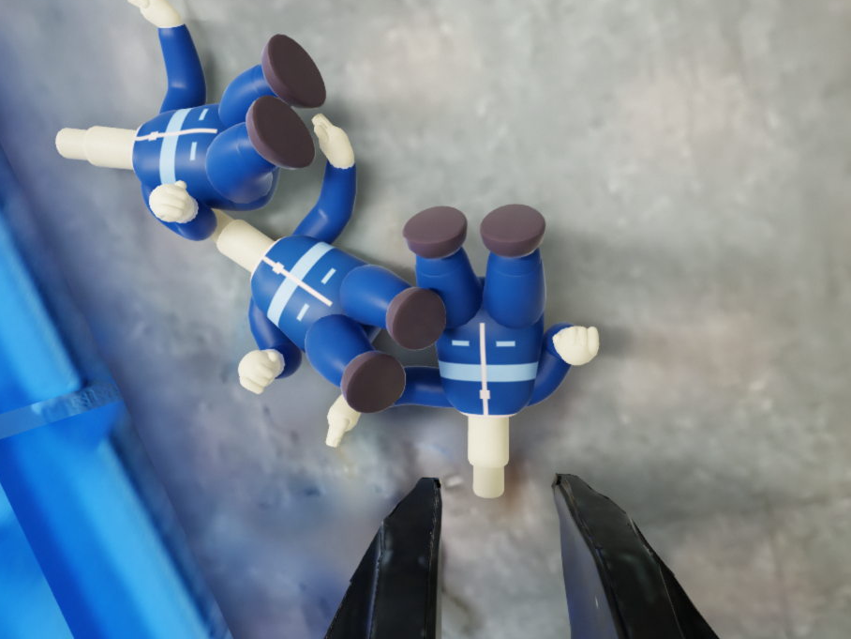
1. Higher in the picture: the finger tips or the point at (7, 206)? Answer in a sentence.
The point at (7, 206) is higher in the picture.
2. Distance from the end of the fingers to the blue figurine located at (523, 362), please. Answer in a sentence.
The blue figurine located at (523, 362) is 0.9 inches away.
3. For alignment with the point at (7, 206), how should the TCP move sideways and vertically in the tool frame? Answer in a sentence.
Shift 4.5 inches to the left and 1.5 inches up.
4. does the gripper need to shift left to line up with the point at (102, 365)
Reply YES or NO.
YES
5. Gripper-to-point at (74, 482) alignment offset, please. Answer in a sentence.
That's 3.4 inches to the left and 0.4 inches down.
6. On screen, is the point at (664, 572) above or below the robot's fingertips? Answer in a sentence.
The point at (664, 572) appears below the robot's fingertips in the photo.
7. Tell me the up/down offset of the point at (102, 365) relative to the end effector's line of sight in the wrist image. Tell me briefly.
0.1 inches up.
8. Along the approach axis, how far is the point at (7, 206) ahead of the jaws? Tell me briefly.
Roughly 1.9 inches.
